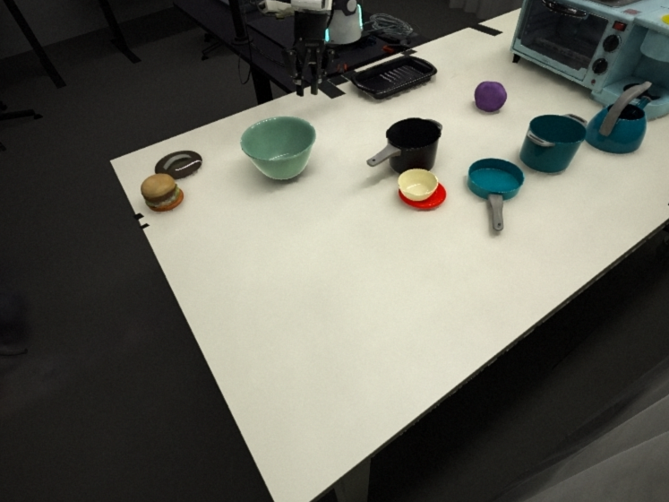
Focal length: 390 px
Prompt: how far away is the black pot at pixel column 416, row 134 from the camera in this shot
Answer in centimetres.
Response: 90.0

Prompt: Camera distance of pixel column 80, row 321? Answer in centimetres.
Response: 158.3

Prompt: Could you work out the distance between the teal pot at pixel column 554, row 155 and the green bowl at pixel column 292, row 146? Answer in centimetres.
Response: 58.1

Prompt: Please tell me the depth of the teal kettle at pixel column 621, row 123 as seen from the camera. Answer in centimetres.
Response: 85.4

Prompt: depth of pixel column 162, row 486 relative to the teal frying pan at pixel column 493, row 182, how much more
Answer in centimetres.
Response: 33.5

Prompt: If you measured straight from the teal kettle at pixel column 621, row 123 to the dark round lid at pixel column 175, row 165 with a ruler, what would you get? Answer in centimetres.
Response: 102.5

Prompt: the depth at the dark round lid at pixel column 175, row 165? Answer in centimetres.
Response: 93.3

